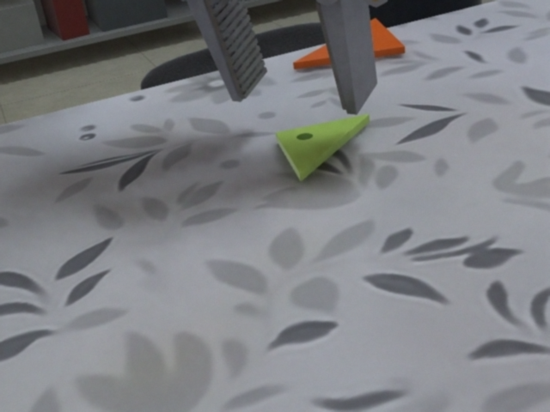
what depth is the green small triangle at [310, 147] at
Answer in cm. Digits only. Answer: 35.4
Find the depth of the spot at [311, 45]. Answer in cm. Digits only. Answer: 139.5
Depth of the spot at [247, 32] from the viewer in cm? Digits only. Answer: 35.4
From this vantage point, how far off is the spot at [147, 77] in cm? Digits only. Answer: 136.8
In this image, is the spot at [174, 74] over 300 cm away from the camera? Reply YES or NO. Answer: NO
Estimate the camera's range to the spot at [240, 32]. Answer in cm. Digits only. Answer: 35.1
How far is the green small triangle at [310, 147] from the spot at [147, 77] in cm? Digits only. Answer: 106.1
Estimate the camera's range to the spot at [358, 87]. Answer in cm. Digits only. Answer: 32.8
